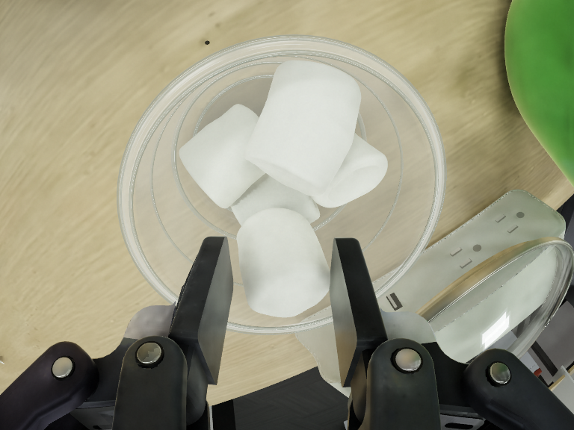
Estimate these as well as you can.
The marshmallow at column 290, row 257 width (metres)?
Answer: 0.028 m
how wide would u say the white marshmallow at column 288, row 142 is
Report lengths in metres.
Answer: 0.026 m
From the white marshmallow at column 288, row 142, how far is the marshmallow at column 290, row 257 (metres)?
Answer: 0.035 m
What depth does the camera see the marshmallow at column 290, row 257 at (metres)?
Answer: 0.087 m
